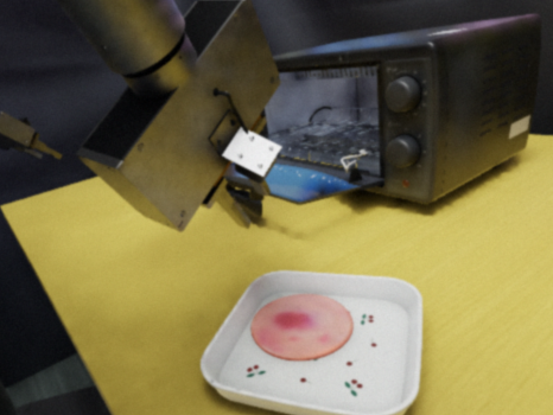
> I need to know: is the white square tray at (x=237, y=371) nearer the camera than the surface at (x=539, y=234) is?
Yes
> Which object, the surface at (x=388, y=18) or the surface at (x=190, y=353), has more distance to the camera?
The surface at (x=388, y=18)
> nearer the camera? the surface at (x=427, y=330) or the surface at (x=419, y=254)
The surface at (x=427, y=330)
> Between the surface at (x=514, y=253) and the pink ham slice at (x=292, y=323), which is at greater depth?
The surface at (x=514, y=253)
